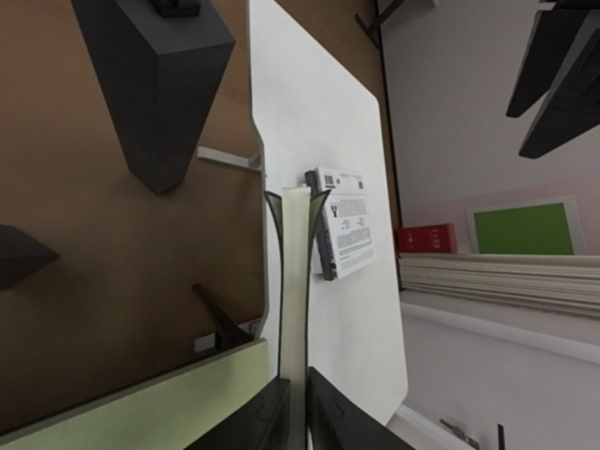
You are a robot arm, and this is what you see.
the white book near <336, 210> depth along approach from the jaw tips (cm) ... 30.1
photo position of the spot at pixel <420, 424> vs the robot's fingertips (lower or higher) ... lower
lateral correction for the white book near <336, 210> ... right
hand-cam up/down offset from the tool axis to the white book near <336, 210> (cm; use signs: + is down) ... -14.2
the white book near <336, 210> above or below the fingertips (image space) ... above
